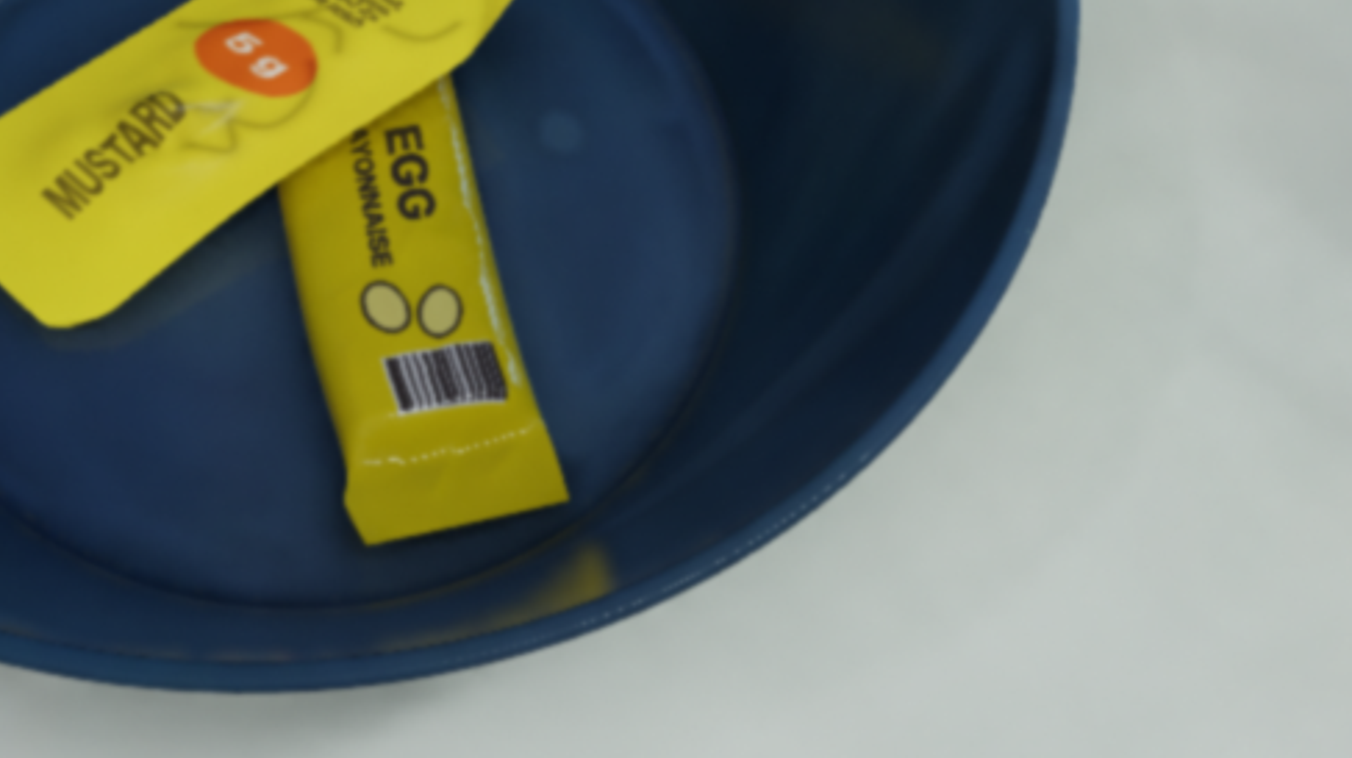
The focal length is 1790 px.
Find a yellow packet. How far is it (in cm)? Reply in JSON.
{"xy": [362, 301], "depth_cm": 24.0}
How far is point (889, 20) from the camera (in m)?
0.230
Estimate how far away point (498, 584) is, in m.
0.210
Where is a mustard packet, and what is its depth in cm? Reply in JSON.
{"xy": [15, 195], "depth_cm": 24.4}
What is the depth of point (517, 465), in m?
0.235
